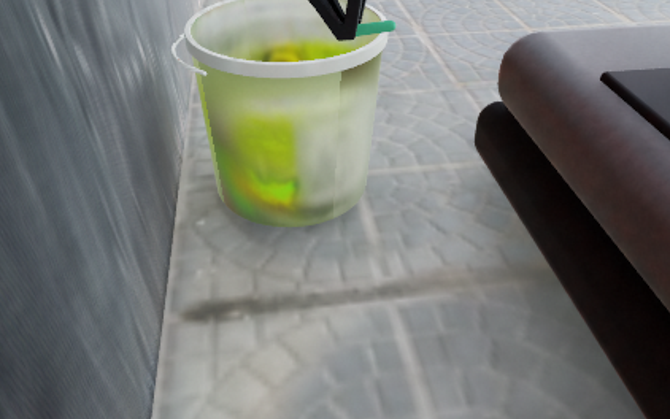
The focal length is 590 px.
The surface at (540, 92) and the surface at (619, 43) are 10cm apart.
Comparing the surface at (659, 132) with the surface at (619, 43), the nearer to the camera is the surface at (659, 132).
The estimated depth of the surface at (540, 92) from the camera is 52cm.
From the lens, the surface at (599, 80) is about 48cm away.
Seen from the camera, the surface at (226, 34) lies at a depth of 64cm.
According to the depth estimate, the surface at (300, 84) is 51cm from the camera.
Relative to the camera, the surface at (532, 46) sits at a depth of 55cm.
